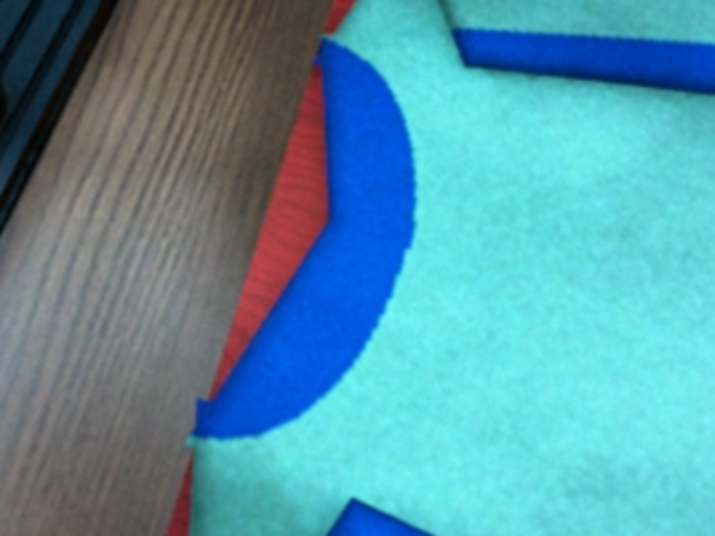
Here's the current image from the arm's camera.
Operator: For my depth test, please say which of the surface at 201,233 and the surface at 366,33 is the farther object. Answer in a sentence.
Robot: In terms of distance to the camera, between the surface at 201,233 and the surface at 366,33 the larger belongs to the surface at 201,233.
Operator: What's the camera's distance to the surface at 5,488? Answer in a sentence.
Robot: The distance between the camera and the surface at 5,488 comes out to 19.1 centimeters.
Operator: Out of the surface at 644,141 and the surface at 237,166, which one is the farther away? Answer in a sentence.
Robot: Depth comparison of the surface at 644,141 and the surface at 237,166: the farther is the surface at 237,166.
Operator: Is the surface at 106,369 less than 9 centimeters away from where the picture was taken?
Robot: no
